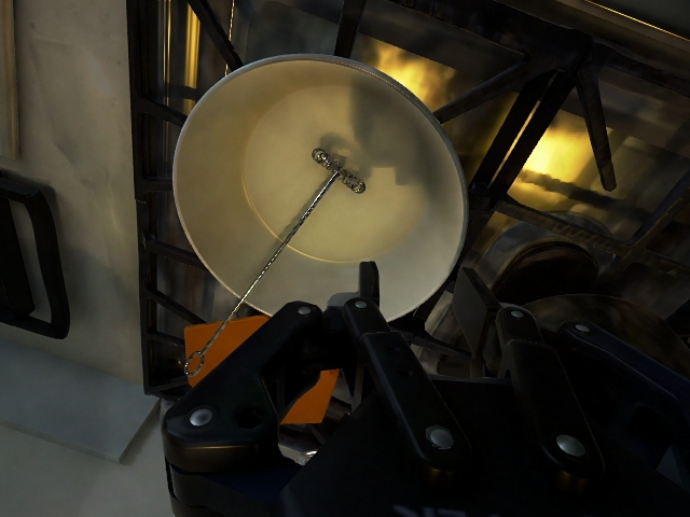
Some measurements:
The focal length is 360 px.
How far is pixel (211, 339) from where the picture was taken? Maybe 0.268 meters.
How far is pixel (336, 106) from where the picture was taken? Maybe 0.238 meters.
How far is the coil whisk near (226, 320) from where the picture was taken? Maybe 0.264 meters.
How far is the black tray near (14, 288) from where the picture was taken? Maybe 0.448 meters.
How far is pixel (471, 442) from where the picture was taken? Maybe 0.077 meters.
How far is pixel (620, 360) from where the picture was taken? Maybe 0.102 meters.
